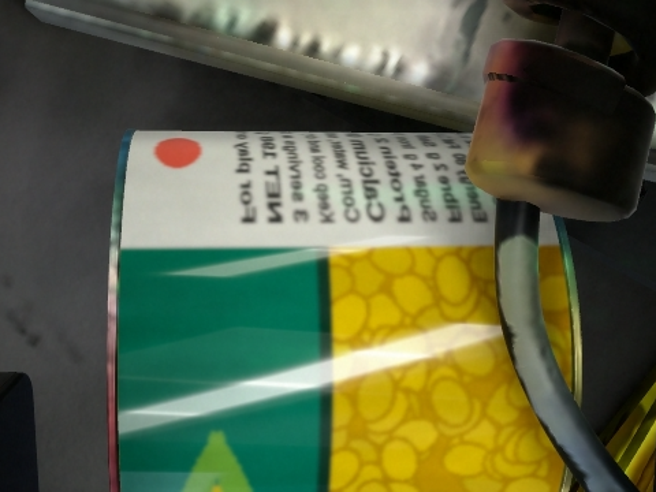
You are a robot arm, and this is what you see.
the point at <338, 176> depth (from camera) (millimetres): 114
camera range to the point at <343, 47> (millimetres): 112
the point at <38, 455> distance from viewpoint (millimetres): 163
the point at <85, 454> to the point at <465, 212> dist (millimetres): 91
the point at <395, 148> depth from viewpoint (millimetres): 121
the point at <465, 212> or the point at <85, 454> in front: point at <465, 212>
